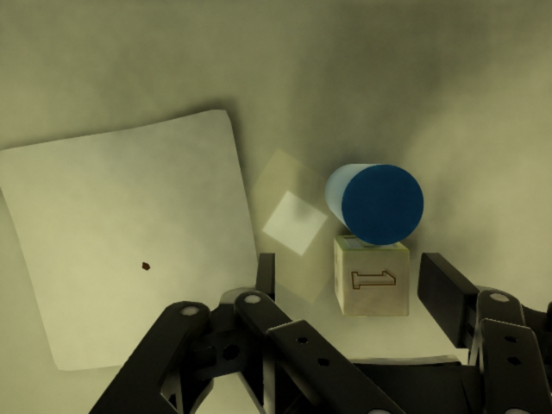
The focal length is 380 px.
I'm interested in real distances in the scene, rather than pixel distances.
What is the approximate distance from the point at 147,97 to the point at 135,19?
3.8 cm

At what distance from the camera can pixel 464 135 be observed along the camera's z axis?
18.6 cm

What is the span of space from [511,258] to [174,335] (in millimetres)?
175

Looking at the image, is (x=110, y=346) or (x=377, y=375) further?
(x=110, y=346)

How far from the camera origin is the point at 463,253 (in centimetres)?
19.3

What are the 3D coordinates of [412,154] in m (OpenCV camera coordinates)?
(0.068, -0.026, 0.188)

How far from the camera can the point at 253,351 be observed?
116 mm

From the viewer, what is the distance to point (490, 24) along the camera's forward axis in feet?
0.590

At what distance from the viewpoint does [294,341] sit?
0.090m

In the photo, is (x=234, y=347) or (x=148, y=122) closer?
(x=234, y=347)

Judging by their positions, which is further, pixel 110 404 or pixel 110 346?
pixel 110 346

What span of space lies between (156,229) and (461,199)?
15.6 centimetres

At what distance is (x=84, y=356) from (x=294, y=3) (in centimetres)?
21.3

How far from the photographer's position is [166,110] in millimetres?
189

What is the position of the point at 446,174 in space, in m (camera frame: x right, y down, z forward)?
(0.085, -0.016, 0.189)

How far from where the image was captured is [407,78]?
184mm

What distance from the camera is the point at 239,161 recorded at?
191mm
